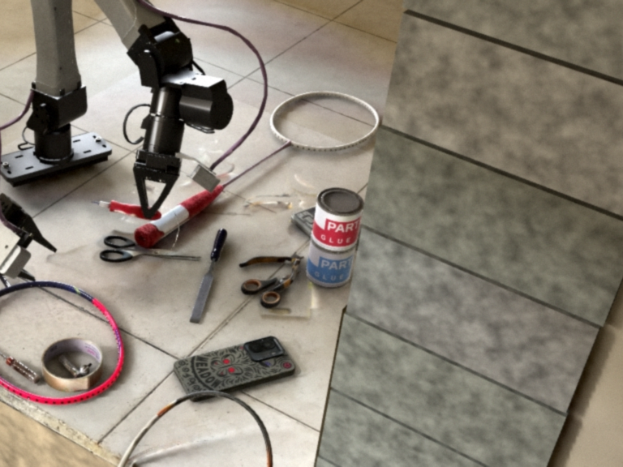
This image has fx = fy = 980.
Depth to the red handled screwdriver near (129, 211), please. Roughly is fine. 1.5 m
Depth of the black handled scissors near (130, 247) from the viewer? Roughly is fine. 1.6 m
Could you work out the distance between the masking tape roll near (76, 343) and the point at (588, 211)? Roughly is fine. 0.9 m
